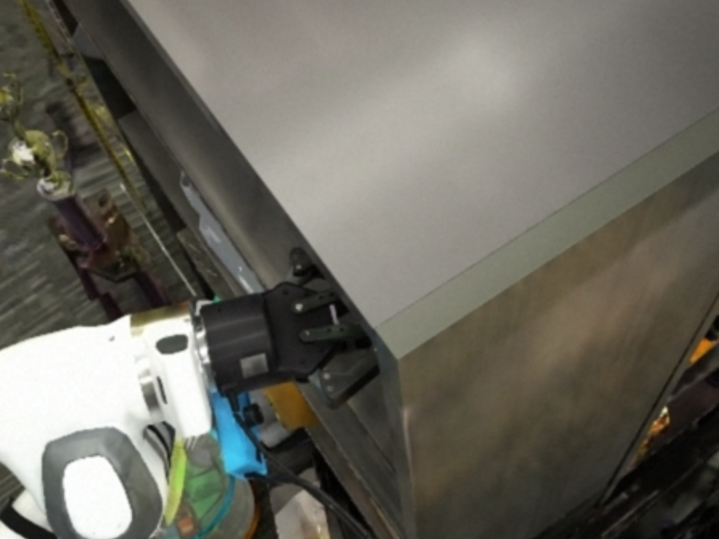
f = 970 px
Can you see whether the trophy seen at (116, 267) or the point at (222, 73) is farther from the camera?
The trophy seen at (116, 267).
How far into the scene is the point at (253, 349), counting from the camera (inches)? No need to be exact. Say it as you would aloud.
Twenty-nine inches.
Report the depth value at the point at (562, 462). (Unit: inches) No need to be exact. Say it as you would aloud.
Forty-eight inches.
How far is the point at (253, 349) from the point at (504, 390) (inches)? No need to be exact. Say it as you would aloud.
Eight inches.
